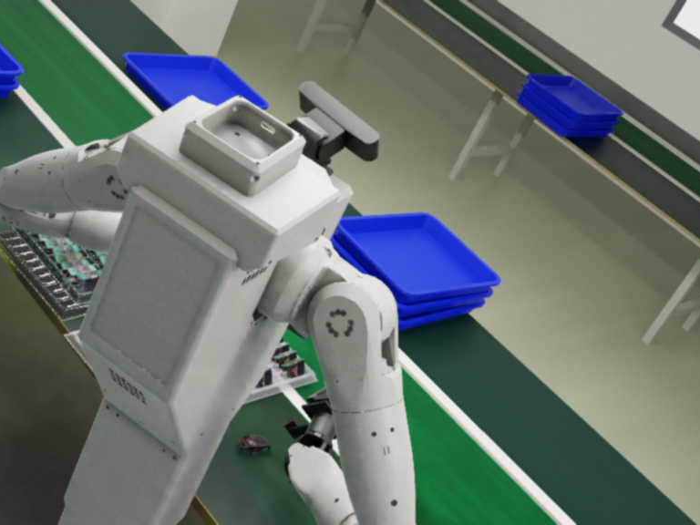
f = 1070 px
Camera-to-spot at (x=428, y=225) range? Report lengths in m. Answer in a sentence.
As far as I can tell, the spot at (x=428, y=225) is 3.34 m from the camera.
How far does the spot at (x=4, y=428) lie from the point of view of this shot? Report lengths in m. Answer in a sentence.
Along the camera's viewing axis, the spot at (x=4, y=428) is 3.05 m out.
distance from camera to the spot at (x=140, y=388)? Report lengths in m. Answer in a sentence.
Measured from the camera, the spot at (x=140, y=388) is 1.59 m away.
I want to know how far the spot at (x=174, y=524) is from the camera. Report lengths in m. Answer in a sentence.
The depth of the spot at (x=174, y=524) is 2.01 m.
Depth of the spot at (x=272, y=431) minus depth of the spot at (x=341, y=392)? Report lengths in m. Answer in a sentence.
Along the optical axis, the spot at (x=272, y=431) is offset behind the spot at (x=341, y=392) by 0.77 m.
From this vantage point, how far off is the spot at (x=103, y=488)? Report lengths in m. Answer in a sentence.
From the viewpoint of this photo, the spot at (x=103, y=488) is 1.91 m away.
